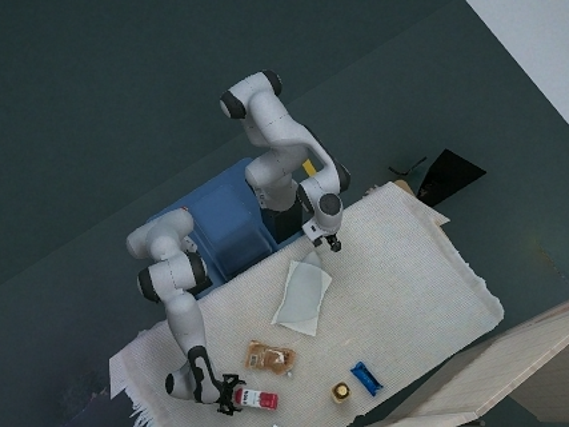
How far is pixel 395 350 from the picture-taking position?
2.376m

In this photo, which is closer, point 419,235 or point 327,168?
point 327,168

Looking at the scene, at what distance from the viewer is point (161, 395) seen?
2.340 metres

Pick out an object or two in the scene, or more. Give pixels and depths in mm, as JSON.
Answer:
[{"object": "brown pouch", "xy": [275, 359], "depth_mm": 2344}, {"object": "white sheet", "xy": [304, 294], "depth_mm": 2418}, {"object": "blue snack packet", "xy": [365, 376], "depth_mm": 2314}]

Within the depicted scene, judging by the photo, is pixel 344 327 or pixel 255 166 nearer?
pixel 255 166

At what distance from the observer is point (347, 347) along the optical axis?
238.4 centimetres

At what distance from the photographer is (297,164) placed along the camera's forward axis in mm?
2265

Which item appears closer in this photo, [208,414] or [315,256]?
[208,414]

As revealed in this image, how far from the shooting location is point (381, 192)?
2.597 meters

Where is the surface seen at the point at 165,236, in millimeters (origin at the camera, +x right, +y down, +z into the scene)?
(-376, 74, 1929)

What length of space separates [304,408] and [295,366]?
0.527 feet

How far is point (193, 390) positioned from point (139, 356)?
458mm

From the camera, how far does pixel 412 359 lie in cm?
236.3

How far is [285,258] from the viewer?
251.1 centimetres

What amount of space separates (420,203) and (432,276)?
31.6cm

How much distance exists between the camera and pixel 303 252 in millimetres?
2517

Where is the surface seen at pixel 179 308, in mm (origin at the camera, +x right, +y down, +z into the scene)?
(-320, 289, 1847)

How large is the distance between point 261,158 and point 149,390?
0.992 metres
